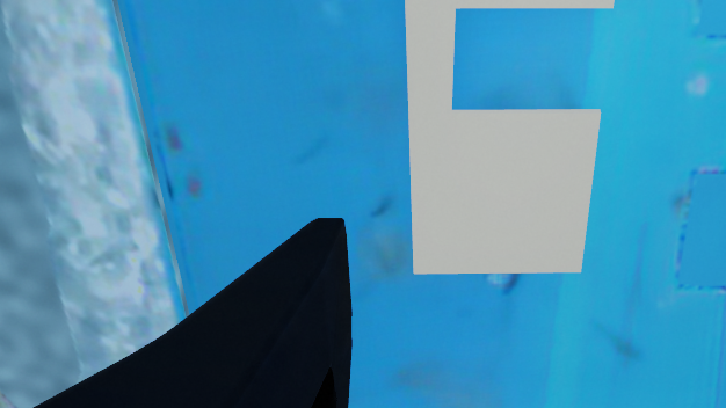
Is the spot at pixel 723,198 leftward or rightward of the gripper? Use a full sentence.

Aligning the TCP with the spot at pixel 723,198 requires a shift to the right.

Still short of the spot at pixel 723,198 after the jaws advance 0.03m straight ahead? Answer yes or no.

No

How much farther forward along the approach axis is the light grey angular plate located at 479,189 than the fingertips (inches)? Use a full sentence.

In the pointing direction, the distance still to close between the jaws and the light grey angular plate located at 479,189 is 0.3in.

